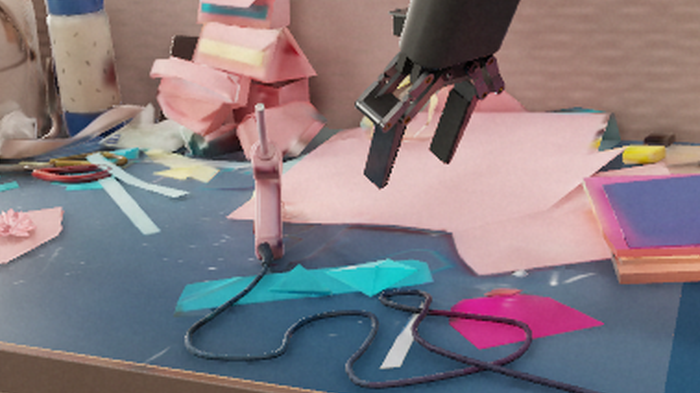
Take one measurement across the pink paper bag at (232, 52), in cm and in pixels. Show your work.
True size ≈ 13.9 cm
Edges: (194, 50), (304, 56)
Size in the image = √((304 - 194)² + (56 - 50)²) = 110 px
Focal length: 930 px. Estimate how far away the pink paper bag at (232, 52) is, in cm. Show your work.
Distance = focal length × true size / size in the image = 930 × 13.9 / 110 = 117.5 cm
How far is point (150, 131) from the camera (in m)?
1.191
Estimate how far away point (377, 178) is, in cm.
71.7
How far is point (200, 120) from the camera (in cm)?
110.8
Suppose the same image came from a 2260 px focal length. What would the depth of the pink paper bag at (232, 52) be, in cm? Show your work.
Distance = focal length × true size / size in the image = 2260 × 13.9 / 110 = 285.6 cm
